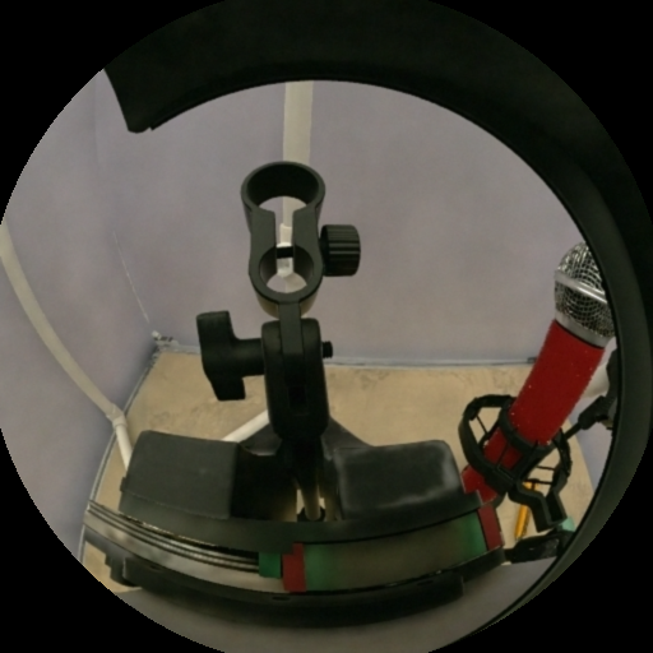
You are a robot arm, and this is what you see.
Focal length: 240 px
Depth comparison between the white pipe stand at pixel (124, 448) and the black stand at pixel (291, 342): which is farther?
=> The white pipe stand, I'd say.
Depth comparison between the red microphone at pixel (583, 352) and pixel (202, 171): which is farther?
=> Pixel (202, 171), I'd say.
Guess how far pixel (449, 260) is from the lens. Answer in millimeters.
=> Roughly 380 millimeters.
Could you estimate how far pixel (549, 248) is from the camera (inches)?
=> Close to 12.8 inches.
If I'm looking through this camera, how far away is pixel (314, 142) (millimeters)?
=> Roughly 267 millimeters.
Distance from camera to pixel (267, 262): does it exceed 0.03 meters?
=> Yes.
